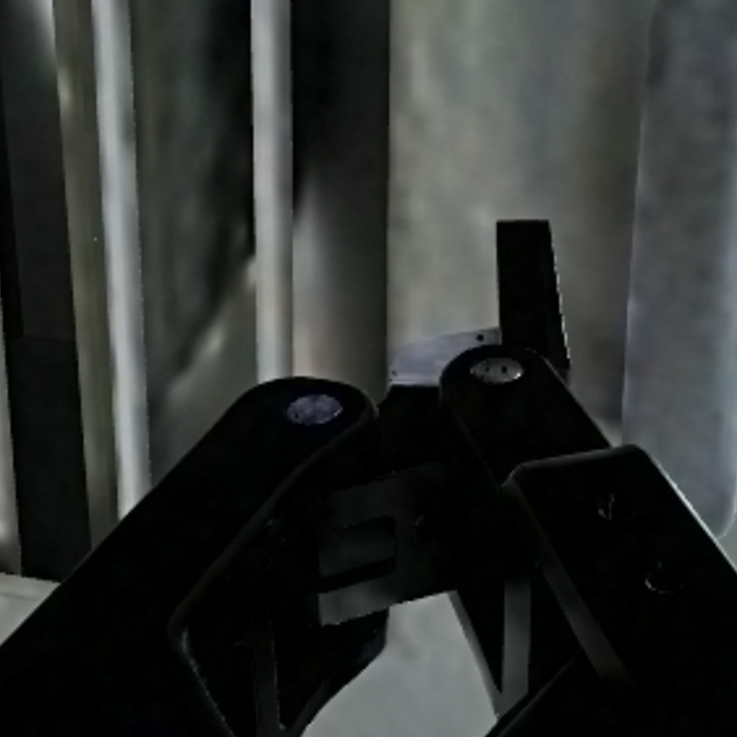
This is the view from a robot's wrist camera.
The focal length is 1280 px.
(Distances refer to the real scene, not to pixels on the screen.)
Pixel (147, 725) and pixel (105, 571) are 0.7 in apart.
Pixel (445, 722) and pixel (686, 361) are 4.0 in apart.
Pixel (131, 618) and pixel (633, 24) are 5.4 in apart.
